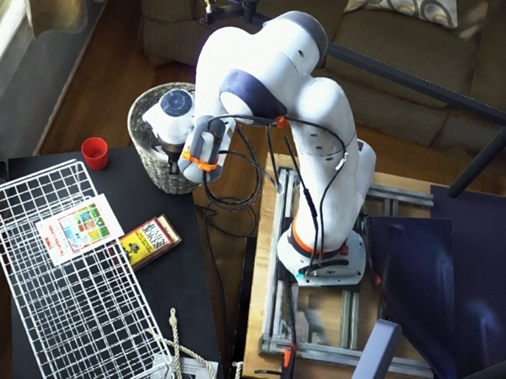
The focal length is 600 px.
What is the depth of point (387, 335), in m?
0.842
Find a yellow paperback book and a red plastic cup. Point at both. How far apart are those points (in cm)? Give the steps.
Yellow paperback book: pixel (153, 240), depth ≈ 178.0 cm
Red plastic cup: pixel (99, 160), depth ≈ 183.9 cm
Difference across the image ≈ 29.5 cm
Depth difference = 183.9 − 178.0 = 5.9 cm
Straight-line distance = √(difference across the image² + depth difference²) = √(29.5² + 5.9²) = 30.1 cm
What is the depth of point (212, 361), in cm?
167.2
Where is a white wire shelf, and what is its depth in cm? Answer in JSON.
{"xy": [149, 371], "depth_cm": 125.1}
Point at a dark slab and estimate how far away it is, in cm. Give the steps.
Pixel: (412, 270)
Edge pixels: (378, 298), (453, 296)
Span in the image = √((453 − 378)² + (298 − 296)²) = 75 px
Actual span ≈ 18.9 cm
Depth = focal length × actual span ÷ span in the image = 600 × 18.9 ÷ 75 = 151.2 cm
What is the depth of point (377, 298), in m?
1.524
